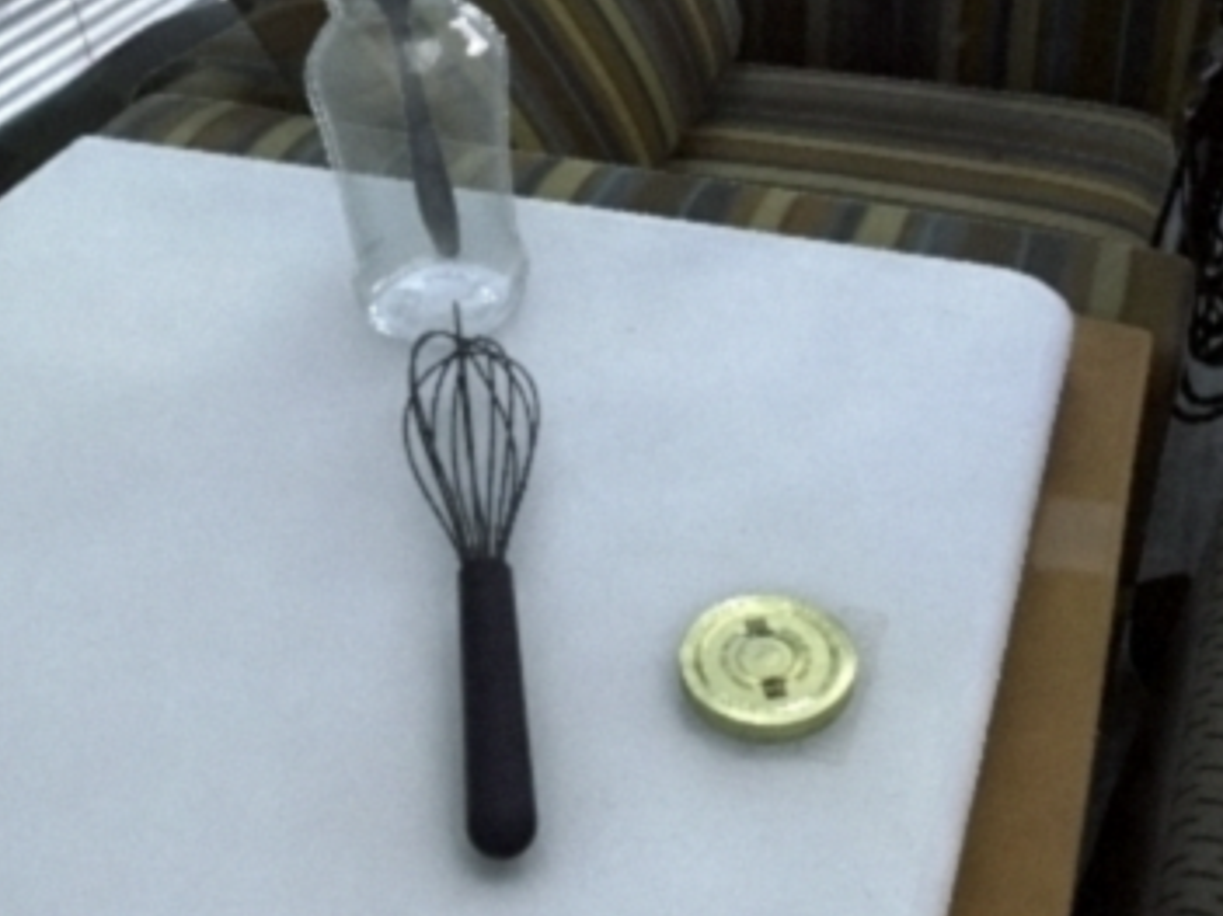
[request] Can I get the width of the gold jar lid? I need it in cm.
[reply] 6.5 cm
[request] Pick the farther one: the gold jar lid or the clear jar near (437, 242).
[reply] the clear jar
